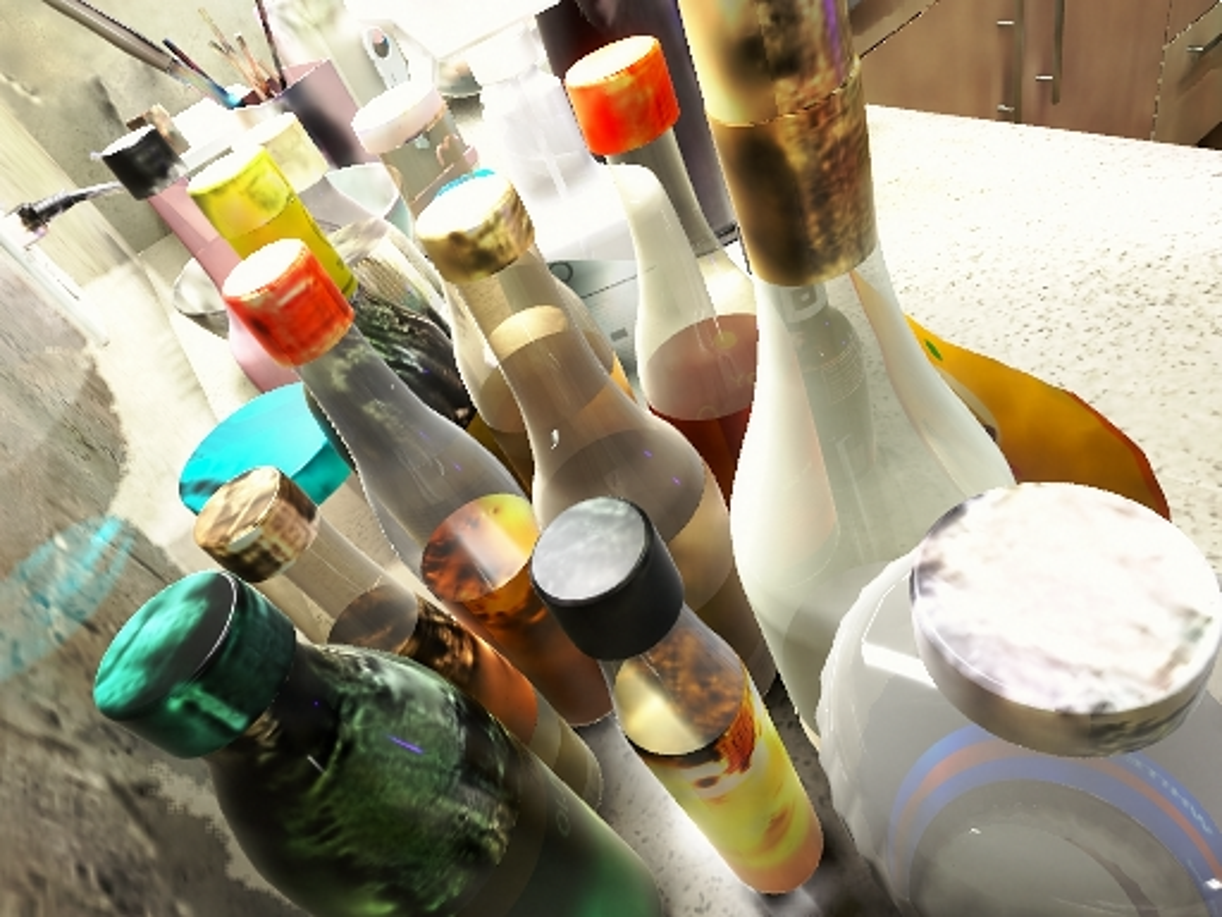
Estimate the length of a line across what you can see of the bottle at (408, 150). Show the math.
True size ≈ 2.4 cm
Opposite edges: (384, 167), (448, 124)
Size in pixels = √((448 - 384)² + (167 - 124)²) = 77 px
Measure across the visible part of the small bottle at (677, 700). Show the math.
True size ≈ 3.7 cm
Opposite edges: (623, 734), (741, 662)
Size in pixels = √((741 - 623)² + (734 - 662)²) = 138 px
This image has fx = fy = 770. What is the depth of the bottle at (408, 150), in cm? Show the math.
Distance from the camera = focal length × true size / size in pixels = 770 × 2.4 / 77 = 24.0 cm
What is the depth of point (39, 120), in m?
1.030
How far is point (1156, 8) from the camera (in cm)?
131.9
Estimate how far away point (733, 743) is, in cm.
20.0
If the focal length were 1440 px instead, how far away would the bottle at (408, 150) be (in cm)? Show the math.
Distance from the camera = focal length × true size / size in pixels = 1440 × 2.4 / 77 = 44.9 cm
